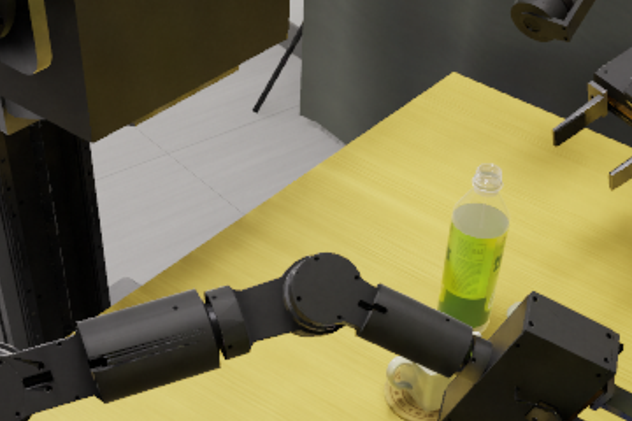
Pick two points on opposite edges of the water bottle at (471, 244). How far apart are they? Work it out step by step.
Actual span ≈ 6.1 cm
Edge pixels: (448, 240), (503, 251)
Apparent span = √((503 − 448)² + (251 − 240)²) = 56 px
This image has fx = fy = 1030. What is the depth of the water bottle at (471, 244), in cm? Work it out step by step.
Depth = focal length × actual span ÷ apparent span = 1030 × 6.1 ÷ 56 = 112.2 cm
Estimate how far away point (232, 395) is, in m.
1.08
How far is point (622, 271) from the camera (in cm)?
132.9
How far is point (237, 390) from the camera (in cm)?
109.1
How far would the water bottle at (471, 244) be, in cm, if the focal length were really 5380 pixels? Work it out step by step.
Depth = focal length × actual span ÷ apparent span = 5380 × 6.1 ÷ 56 = 586.0 cm
